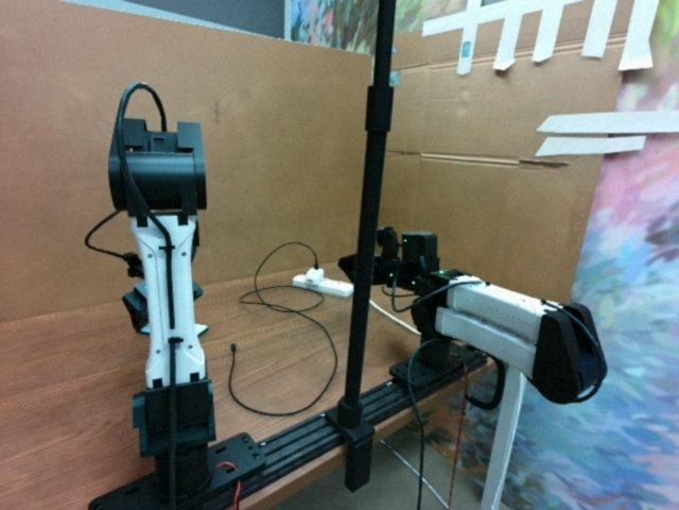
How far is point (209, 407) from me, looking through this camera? 452 millimetres.
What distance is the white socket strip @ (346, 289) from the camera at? 1199 millimetres.
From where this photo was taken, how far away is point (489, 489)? 1296 millimetres.
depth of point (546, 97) 1056 millimetres.
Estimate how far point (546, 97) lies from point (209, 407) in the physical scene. 1136 millimetres.
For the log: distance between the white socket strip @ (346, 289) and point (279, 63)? 766 millimetres.
